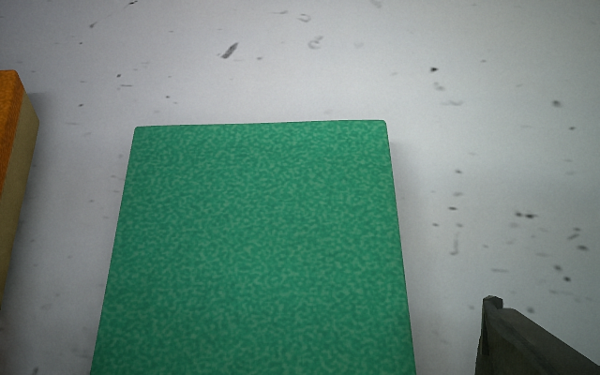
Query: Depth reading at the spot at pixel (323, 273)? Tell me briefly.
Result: Somewhere near 16.1 centimetres.
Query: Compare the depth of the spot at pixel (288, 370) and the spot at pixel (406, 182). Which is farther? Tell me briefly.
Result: The spot at pixel (406, 182), I'd say.
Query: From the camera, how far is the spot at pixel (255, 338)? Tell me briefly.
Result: Close to 15.2 centimetres.
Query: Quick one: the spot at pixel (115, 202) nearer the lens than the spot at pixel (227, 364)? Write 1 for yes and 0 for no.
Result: 0
